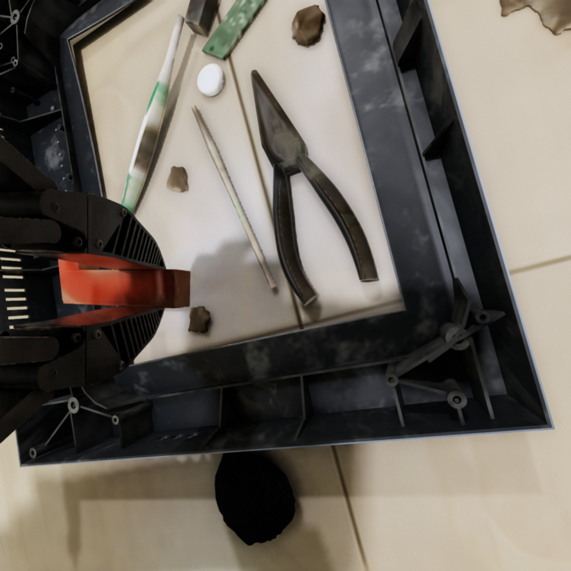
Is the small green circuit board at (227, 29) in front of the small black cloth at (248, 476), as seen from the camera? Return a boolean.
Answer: false
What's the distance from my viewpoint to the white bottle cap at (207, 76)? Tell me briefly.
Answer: Somewhere near 0.231 meters.
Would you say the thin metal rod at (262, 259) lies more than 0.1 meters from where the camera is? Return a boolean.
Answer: true
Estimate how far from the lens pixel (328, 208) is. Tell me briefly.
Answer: Maybe 0.194 meters.
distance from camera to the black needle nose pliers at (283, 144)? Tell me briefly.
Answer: About 0.205 meters.
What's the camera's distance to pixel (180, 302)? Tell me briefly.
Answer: Roughly 0.167 meters.
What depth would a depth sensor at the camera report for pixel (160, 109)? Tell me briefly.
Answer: Estimated at 0.236 meters.
